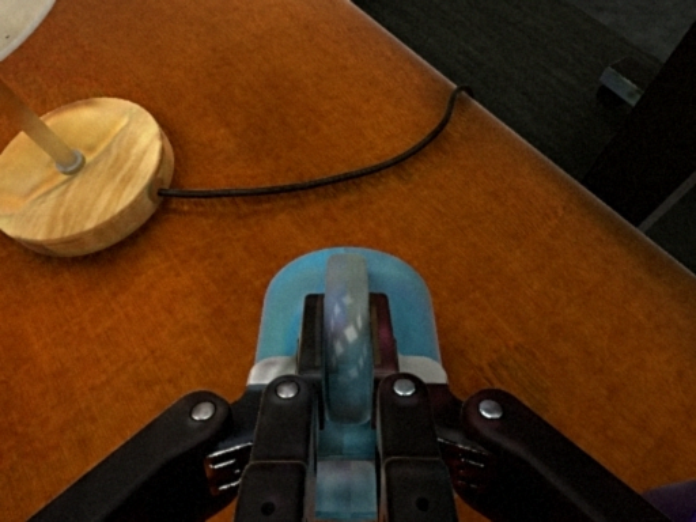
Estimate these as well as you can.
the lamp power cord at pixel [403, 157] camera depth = 0.315 metres.
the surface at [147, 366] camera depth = 0.252 metres.
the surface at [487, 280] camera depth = 0.278 metres.
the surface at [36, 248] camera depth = 0.279 metres.
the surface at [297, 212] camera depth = 0.300 metres.
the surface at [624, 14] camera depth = 1.154 metres.
